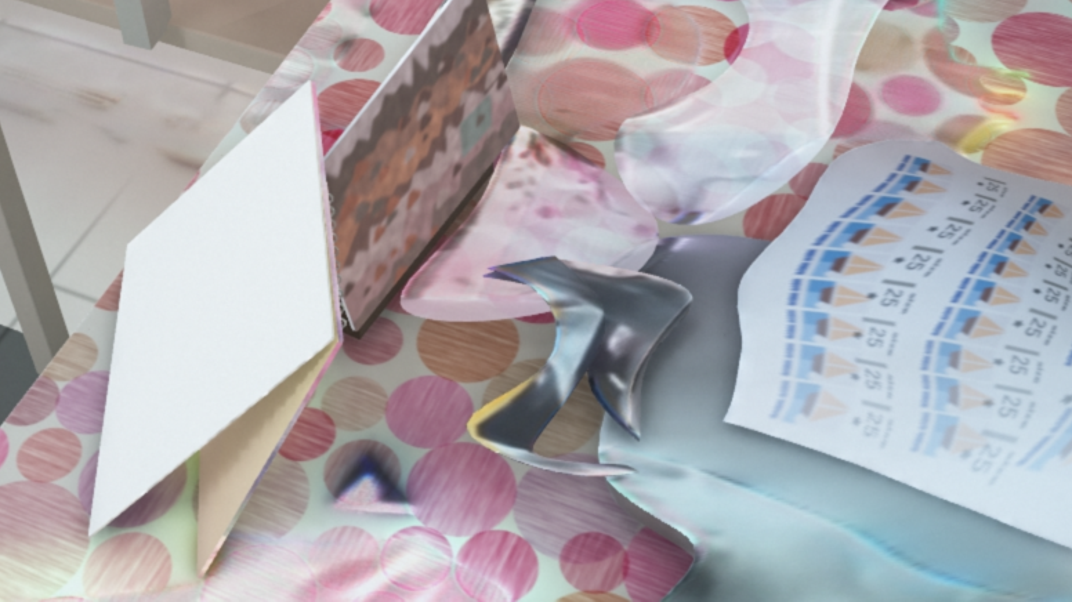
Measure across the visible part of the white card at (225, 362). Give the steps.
True size ≈ 23.2 cm
Endpoints: (197, 577), (257, 127)
Size in the image = √((257 - 197)² + (577 - 127)²) = 454 px
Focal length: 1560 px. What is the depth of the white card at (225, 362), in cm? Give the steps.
Depth = focal length × true size / size in the image = 1560 × 23.2 / 454 = 79.7 cm
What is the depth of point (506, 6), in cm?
104.2
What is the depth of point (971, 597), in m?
0.716
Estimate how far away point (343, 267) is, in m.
0.821
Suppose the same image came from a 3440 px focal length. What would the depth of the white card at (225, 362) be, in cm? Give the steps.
Depth = focal length × true size / size in the image = 3440 × 23.2 / 454 = 175.8 cm
